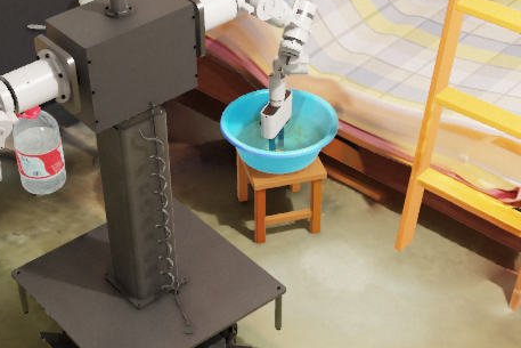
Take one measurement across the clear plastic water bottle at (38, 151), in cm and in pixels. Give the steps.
Actual span ~ 16.5 cm
Opposite edges: (16, 155), (62, 147)
Span in the image = sqrt((62 - 16)**2 + (155 - 147)**2) = 47 px
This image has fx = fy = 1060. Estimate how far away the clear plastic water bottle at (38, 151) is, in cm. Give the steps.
Distance = focal length * actual span / span in the image = 1060 * 16.5 / 47 = 372.1 cm
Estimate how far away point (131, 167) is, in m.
2.649
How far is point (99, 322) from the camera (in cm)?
289.5
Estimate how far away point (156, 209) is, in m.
2.718
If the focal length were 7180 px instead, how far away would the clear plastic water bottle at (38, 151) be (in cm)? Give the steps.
Distance = focal length * actual span / span in the image = 7180 * 16.5 / 47 = 2520.6 cm
